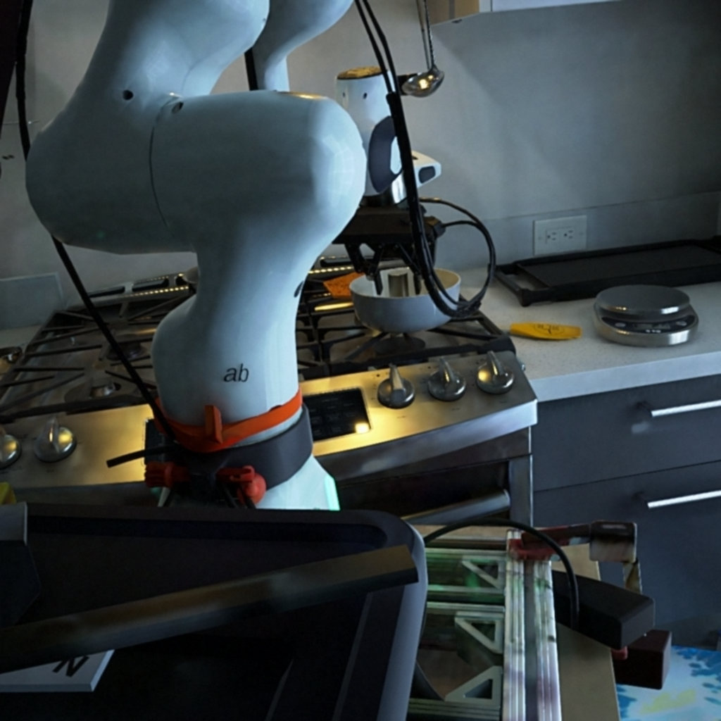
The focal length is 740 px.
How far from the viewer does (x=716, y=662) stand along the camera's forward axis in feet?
4.328

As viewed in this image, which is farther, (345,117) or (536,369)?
(536,369)

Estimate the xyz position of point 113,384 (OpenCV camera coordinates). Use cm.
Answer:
(-38.9, 3.8, 117.1)

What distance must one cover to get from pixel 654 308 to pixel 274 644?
0.987 metres

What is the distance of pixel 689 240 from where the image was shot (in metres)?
1.598

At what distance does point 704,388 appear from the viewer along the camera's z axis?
45.05 inches

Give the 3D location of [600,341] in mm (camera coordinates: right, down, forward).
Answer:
(380, -30, 1178)

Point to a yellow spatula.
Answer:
[531, 329]

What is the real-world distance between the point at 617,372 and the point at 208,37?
779 mm

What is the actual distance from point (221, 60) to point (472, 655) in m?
0.493

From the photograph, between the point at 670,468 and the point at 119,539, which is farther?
the point at 670,468

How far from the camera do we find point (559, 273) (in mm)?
1485

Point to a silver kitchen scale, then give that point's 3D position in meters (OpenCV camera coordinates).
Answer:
[613,316], at (0.413, -0.072, 1.213)

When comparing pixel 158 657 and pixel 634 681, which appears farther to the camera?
pixel 634 681

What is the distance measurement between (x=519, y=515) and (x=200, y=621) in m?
0.843

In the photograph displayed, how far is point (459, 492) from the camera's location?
3.506ft

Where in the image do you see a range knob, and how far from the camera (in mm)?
(398, 386), 980 mm

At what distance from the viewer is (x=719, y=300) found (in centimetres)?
131.2

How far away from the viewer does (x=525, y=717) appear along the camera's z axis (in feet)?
1.652

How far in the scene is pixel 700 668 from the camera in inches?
51.17
